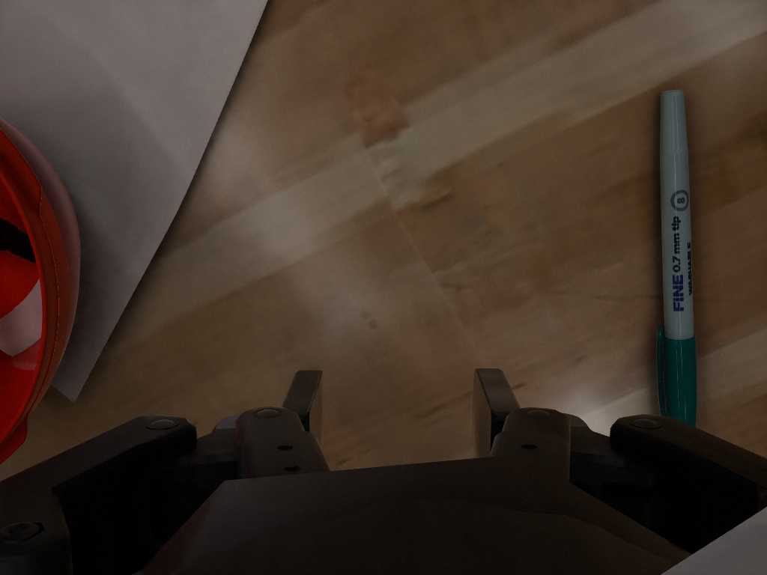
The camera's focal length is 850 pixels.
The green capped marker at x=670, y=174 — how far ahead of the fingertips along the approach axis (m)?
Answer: 0.113
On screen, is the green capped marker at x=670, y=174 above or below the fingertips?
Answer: Above.
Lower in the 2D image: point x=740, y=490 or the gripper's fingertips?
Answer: Point x=740, y=490.
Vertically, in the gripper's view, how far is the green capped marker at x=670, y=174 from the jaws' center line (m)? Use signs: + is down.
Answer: -0.053
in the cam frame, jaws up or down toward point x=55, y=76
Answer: up
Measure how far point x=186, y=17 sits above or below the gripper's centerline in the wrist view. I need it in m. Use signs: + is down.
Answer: -0.108
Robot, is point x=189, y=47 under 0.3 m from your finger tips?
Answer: Yes.
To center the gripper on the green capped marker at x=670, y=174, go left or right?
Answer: right
